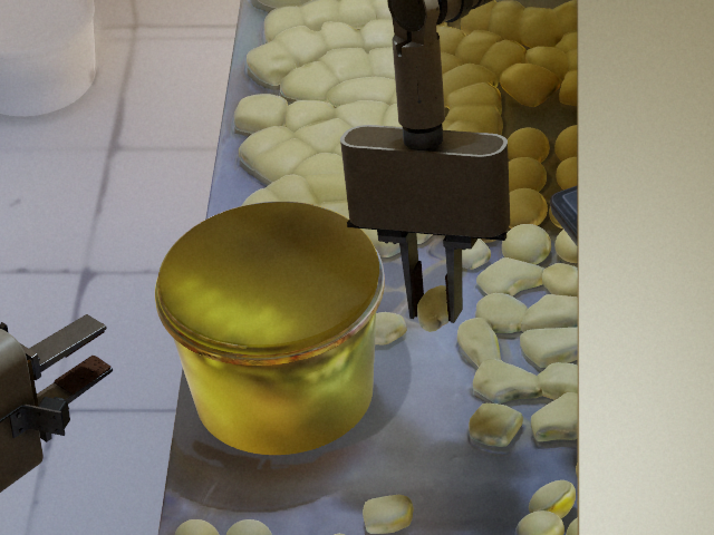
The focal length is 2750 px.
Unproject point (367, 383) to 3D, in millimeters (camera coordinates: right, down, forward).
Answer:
(10, 113, 2674)

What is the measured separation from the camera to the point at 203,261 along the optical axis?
104.14 inches

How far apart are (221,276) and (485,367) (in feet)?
0.928

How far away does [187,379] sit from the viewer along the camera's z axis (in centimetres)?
266.6

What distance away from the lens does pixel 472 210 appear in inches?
96.96

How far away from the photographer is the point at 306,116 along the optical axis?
302.5 cm

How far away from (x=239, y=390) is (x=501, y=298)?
0.325 meters

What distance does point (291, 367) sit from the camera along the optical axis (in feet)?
8.443

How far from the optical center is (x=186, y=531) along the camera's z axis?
2.547m

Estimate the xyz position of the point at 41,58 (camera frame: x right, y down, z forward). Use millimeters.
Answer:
(-507, -336, 4429)

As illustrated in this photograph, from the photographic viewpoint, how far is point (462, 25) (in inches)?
124.08

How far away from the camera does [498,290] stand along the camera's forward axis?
2.798 meters

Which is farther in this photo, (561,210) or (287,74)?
(287,74)

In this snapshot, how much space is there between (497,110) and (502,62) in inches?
3.35

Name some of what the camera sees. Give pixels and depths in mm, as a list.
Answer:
- yellow container (259, 280): 2618 mm

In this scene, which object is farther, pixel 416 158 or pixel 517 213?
pixel 517 213

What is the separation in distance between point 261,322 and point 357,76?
581 millimetres

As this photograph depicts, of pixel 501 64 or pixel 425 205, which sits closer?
pixel 425 205
